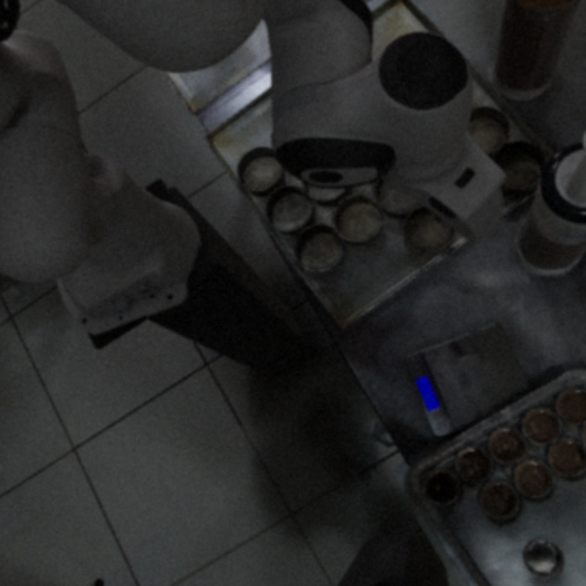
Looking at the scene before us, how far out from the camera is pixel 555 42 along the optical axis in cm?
81.5

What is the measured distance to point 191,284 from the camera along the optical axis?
0.953 metres

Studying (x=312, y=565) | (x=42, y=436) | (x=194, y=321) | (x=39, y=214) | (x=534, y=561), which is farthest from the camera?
(x=42, y=436)

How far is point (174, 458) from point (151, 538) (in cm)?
22.1

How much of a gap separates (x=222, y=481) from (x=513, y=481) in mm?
1126

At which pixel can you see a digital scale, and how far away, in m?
(461, 371), 0.860 m

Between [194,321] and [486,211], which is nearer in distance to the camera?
[486,211]

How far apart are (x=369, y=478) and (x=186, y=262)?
100.9cm

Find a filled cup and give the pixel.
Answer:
[569,455]

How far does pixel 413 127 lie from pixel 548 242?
0.873 ft

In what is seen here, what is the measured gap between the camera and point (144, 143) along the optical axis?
2073mm

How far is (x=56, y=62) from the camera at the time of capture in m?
0.665

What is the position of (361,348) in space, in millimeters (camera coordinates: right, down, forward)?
(89, 72, 904)

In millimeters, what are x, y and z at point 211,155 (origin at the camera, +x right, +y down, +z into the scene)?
(-242, -404, 2022)

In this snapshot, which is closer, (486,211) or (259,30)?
(486,211)

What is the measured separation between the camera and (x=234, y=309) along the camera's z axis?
3.897 feet

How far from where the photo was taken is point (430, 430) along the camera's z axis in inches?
34.12

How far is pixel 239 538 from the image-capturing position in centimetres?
176.7

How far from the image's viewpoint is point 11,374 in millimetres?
1988
